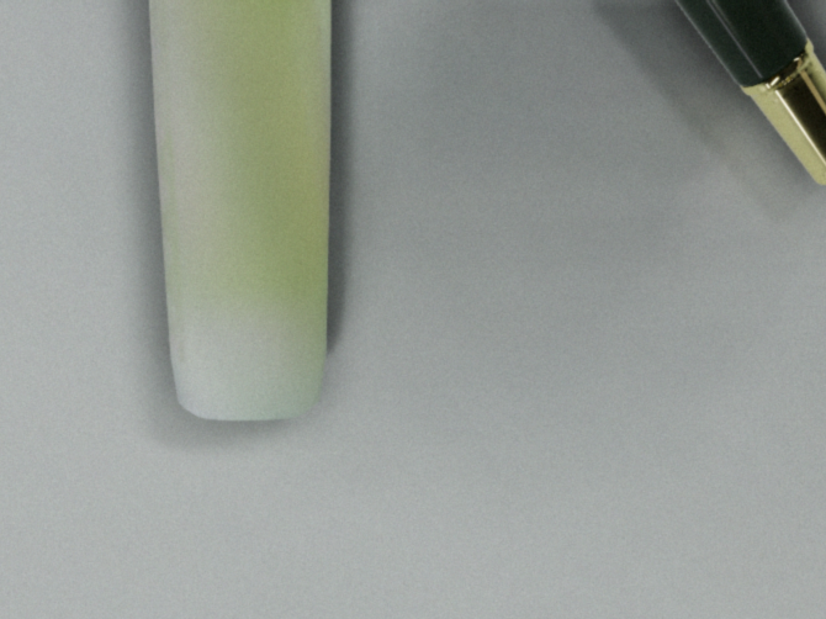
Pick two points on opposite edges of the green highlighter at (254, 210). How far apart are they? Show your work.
Physical size ≈ 2.5 cm
Opposite edges: (160, 210), (328, 210)
Size in pixels = 328 - 160 = 168 px
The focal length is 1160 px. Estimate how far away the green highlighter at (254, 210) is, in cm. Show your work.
Distance from the camera = focal length · physical size / size in pixels = 1160 · 2.5 / 168 = 17.3 cm
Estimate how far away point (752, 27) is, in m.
0.160
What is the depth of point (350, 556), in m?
0.213
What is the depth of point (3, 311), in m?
0.190
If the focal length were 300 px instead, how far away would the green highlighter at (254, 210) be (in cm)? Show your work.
Distance from the camera = focal length · physical size / size in pixels = 300 · 2.5 / 168 = 4.5 cm
